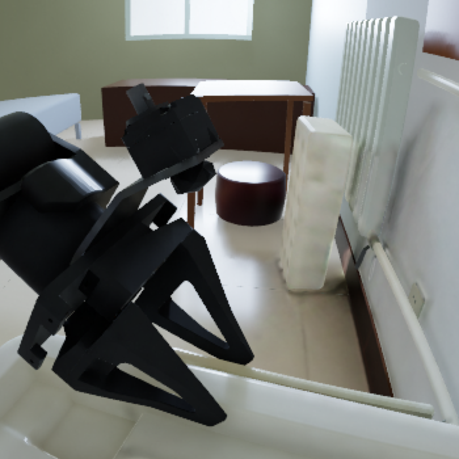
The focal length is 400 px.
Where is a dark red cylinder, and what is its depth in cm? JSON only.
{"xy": [260, 190], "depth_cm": 177.9}
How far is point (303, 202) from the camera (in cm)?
129.6
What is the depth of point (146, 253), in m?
0.184
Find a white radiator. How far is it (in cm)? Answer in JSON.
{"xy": [366, 96], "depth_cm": 105.6}
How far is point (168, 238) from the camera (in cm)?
19.8
